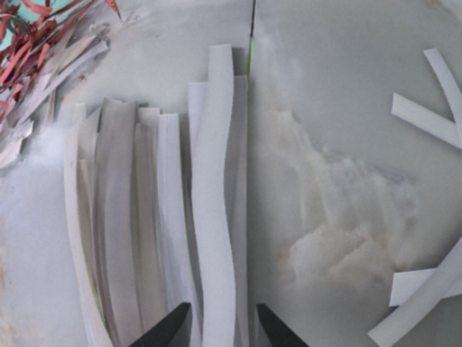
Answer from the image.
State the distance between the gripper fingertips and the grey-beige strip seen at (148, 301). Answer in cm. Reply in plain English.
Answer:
Straight-line range from the fingertips to the grey-beige strip seen at (148, 301): 4.9cm.
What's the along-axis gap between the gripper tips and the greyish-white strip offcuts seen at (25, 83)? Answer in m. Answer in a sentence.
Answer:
The along-axis distance from the fingertips to the greyish-white strip offcuts seen at (25, 83) works out to 0.145m.
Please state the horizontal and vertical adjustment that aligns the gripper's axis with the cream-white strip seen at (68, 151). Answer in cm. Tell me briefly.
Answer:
You'd move 12.8cm to the left and 7.3cm up.
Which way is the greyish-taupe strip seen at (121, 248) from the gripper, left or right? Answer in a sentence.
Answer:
The lateral correction needed for the greyish-taupe strip seen at (121, 248) is to the left.
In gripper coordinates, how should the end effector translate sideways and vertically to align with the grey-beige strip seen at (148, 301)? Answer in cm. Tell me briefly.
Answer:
Move 4.4cm to the left and 1.2cm down.
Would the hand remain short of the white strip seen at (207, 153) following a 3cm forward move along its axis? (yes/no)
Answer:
Yes
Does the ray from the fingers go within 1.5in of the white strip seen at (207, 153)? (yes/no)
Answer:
No
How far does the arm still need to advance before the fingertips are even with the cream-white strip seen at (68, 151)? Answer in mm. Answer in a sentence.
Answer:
The forward distance from the fingertips along the gripper's pointing direction to the cream-white strip seen at (68, 151) is 75mm.
